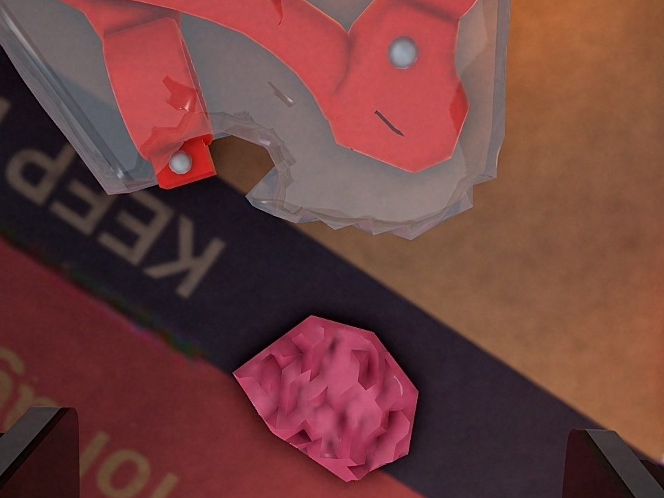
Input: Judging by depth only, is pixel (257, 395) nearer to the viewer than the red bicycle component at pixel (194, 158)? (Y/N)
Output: N
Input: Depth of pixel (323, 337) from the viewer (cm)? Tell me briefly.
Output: Along the camera's viewing axis, pixel (323, 337) is 26.2cm out.
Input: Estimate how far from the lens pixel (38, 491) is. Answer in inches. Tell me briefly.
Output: The estimated depth of pixel (38, 491) from the camera is 5.0in.
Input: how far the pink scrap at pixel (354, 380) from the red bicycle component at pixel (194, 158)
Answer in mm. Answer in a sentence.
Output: Measured in 3D, the distance from the pink scrap at pixel (354, 380) to the red bicycle component at pixel (194, 158) is 88mm.
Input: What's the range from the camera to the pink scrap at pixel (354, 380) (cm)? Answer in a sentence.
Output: The distance from the camera to the pink scrap at pixel (354, 380) is 26.3cm.
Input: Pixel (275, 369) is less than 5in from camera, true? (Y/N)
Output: N
